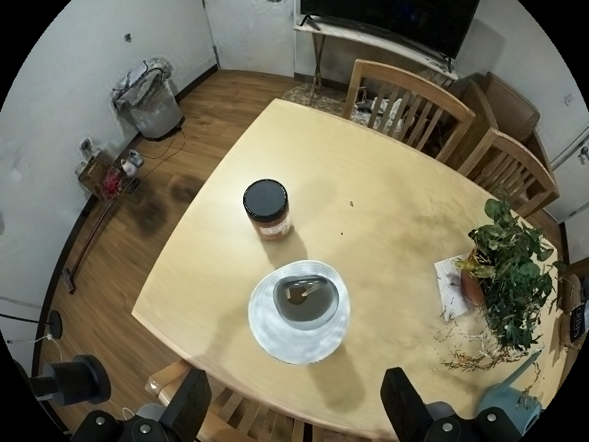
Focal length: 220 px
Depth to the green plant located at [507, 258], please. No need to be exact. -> 0.26 meters
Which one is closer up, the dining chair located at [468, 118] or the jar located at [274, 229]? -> The jar
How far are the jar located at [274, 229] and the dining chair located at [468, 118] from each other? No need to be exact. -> 0.75 meters
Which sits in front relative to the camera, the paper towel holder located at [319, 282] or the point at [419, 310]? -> The paper towel holder located at [319, 282]
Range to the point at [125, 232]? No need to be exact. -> 1.23 meters
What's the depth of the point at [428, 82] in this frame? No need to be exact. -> 0.54 meters
